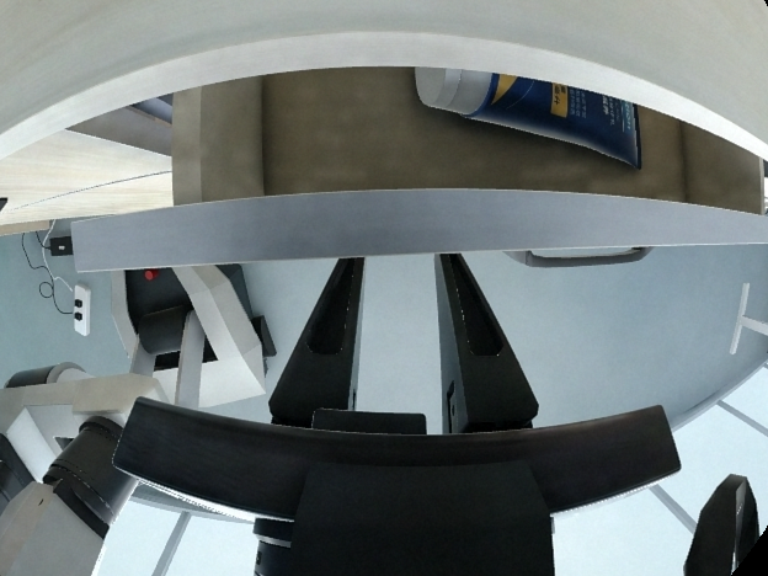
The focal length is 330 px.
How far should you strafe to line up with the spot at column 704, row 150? right by 28.5cm
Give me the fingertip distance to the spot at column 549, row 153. approximately 15.6cm
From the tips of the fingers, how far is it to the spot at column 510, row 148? approximately 13.3cm
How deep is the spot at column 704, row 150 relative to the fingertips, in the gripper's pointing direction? approximately 12.5cm
